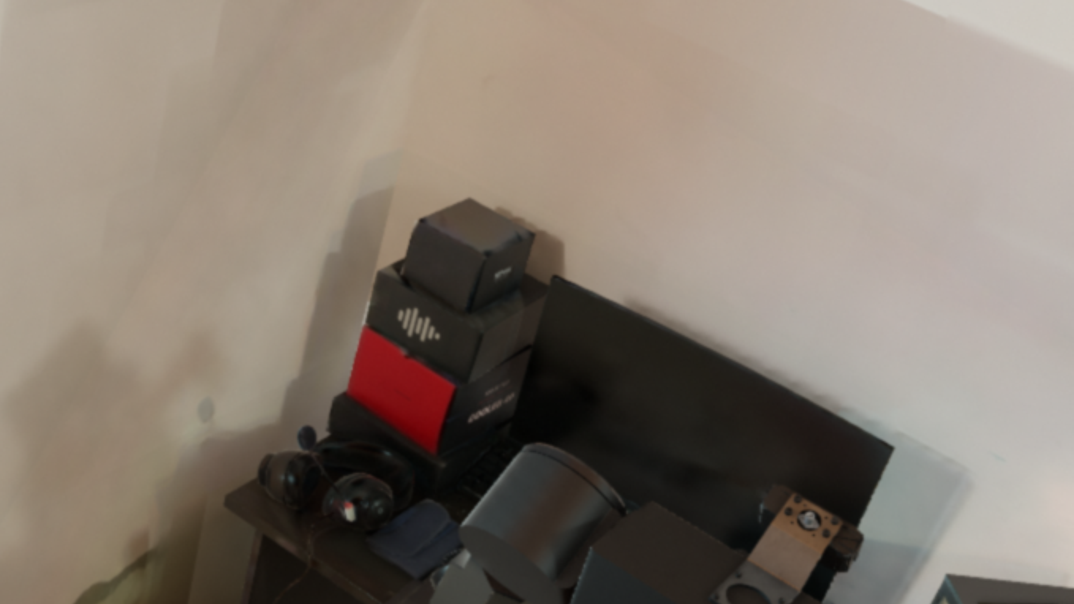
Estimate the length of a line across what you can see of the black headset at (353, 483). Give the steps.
Physical size ≈ 22.9 cm
Edges: (262, 459), (410, 499)
Size in pixels = √((410 - 262)² + (499 - 459)²) = 153 px
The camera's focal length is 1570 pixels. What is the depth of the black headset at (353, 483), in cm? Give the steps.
Depth = focal length × physical size / size in pixels = 1570 × 22.9 / 153 = 235.0 cm
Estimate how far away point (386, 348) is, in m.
2.40
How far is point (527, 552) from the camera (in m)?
1.36
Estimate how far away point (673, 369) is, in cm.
220.8
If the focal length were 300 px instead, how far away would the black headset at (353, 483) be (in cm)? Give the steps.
Depth = focal length × physical size / size in pixels = 300 × 22.9 / 153 = 44.9 cm
